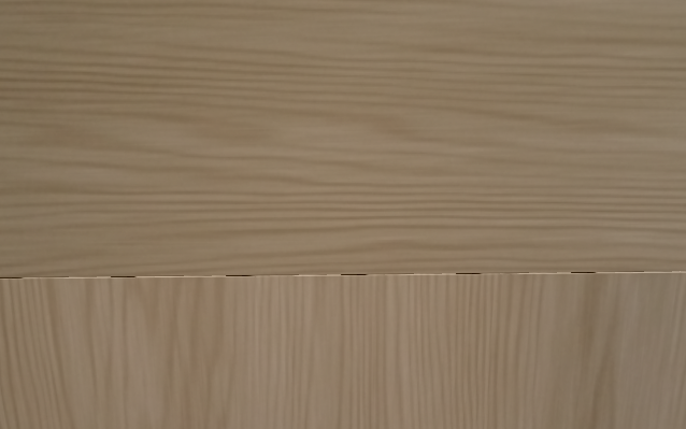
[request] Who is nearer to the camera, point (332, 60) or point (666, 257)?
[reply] Point (332, 60).
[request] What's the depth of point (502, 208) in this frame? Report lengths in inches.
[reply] 6.1 inches.
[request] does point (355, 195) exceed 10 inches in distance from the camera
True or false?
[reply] False.
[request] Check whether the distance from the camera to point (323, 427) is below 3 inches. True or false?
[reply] False.
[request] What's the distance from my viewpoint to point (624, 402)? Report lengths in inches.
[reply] 7.0 inches.
